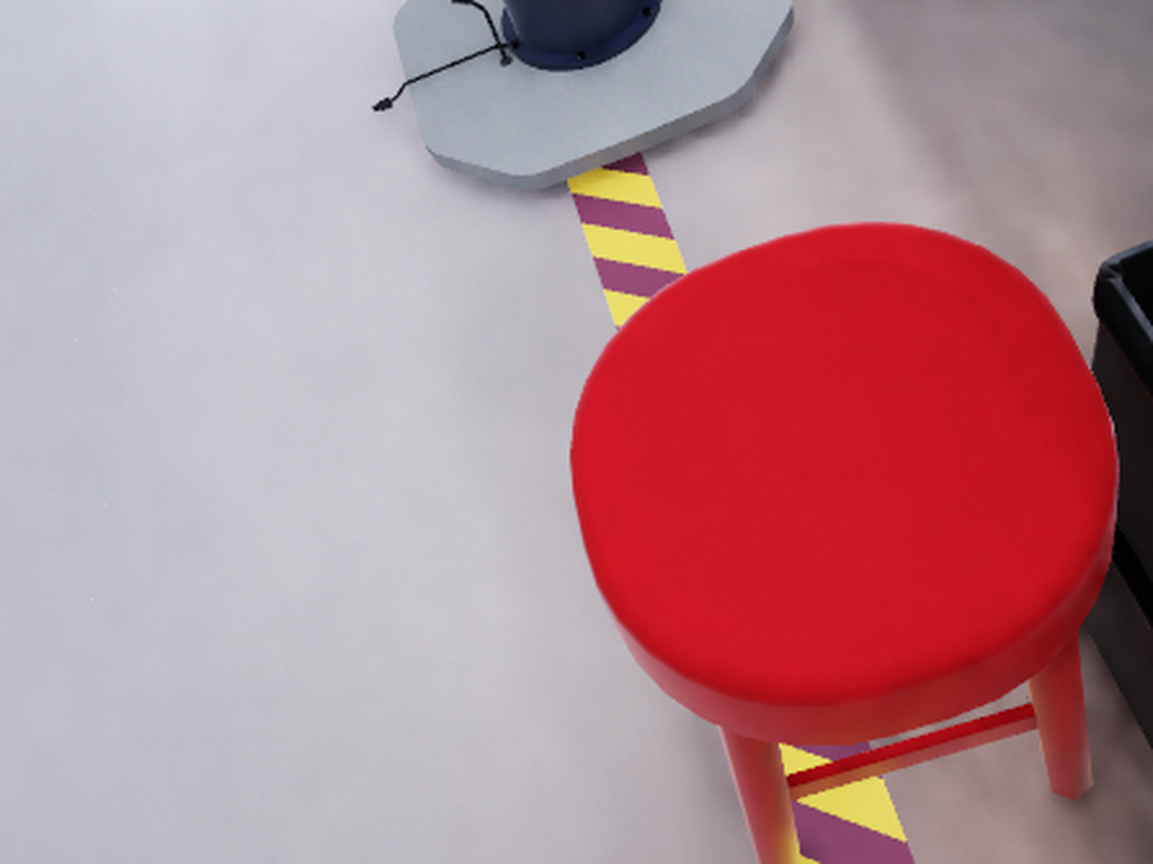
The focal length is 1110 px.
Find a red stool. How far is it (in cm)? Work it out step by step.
Position in the image: (860, 462)
Opposite edges: (606, 610), (1119, 462)
Size in pixels = √((1119 − 606)² + (610 − 462)²) = 534 px
Actual size ≈ 27.4 cm
Depth = focal length × actual size ÷ size in pixels = 1110 × 27.4 ÷ 534 = 57.0 cm
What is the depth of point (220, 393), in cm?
133.2
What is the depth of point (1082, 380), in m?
0.58
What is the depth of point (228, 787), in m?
1.10
